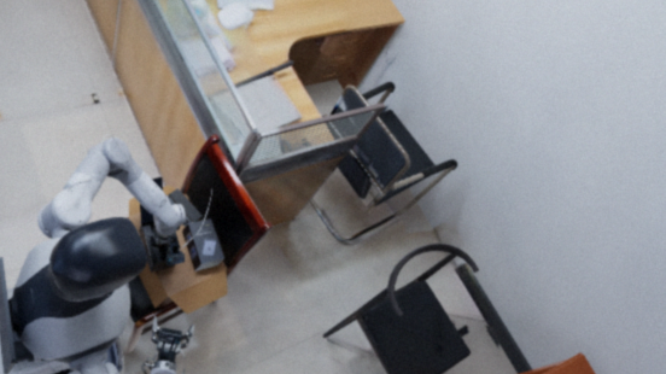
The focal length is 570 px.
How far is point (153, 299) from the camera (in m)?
2.227
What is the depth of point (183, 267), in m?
2.257
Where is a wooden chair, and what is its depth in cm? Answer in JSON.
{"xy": [234, 233], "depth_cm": 222.8}
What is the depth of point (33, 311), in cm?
141.6
